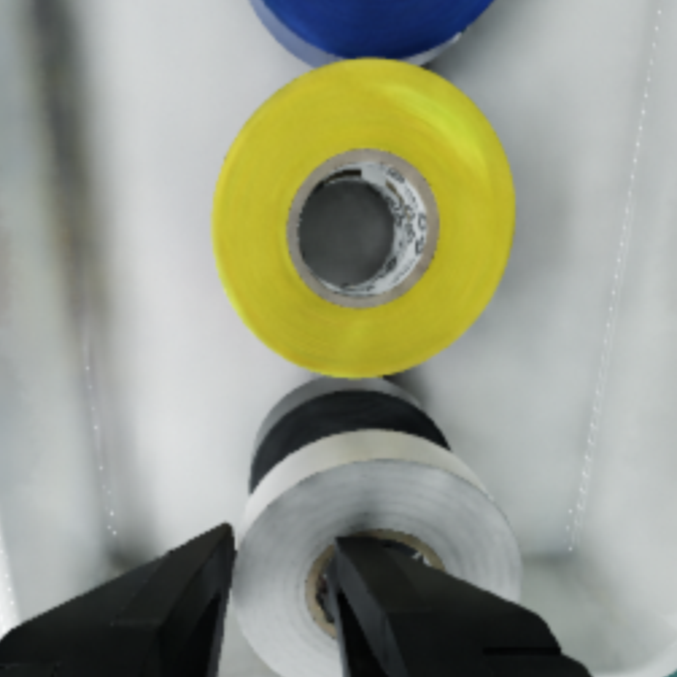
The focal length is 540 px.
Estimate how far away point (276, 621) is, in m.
0.146
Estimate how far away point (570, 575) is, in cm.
20.0
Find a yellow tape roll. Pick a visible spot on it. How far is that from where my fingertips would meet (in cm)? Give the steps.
Where the fingertips would meet: pixel (279, 557), depth ≈ 15.7 cm
Yellow tape roll: pixel (373, 109), depth ≈ 12.6 cm
Forward = object depth − fingertip depth = 12.6 − 15.7 = -3.1 cm
Right of the fingertips ≈ 2.2 cm
Down from the fingertips ≈ -11.2 cm
Distance = √(forward² + right² + down²) = √((-3.1)² + 2.2² + (-11.2)²) = 11.8 cm
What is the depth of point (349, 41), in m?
0.138
